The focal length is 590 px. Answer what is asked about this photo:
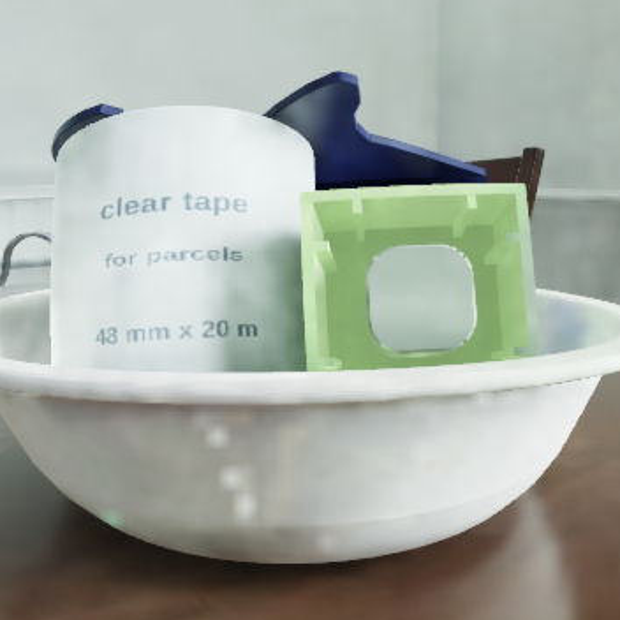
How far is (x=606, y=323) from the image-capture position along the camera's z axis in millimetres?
97

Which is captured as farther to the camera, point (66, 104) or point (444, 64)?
point (444, 64)

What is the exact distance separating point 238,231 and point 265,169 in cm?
1.2

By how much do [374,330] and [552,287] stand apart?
1.194 m

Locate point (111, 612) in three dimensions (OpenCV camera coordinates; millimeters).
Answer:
(-27, 38, 66)

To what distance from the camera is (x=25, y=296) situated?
0.127m

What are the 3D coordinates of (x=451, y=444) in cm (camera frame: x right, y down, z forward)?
(1.5, 1.5, 6.1)

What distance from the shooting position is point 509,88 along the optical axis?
1.218m

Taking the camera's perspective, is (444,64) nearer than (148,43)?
No

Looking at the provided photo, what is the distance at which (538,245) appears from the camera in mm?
1187

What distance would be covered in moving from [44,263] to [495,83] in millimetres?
1027

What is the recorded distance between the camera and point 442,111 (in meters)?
1.397

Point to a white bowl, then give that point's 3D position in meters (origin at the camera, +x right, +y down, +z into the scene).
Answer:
[411, 448], at (0.011, 0.015, 0.060)

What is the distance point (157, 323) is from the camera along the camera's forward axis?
84 millimetres

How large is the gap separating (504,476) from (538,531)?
2.4cm

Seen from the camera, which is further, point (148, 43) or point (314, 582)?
point (148, 43)

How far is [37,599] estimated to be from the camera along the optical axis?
2.66 inches

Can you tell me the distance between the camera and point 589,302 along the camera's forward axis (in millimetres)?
118
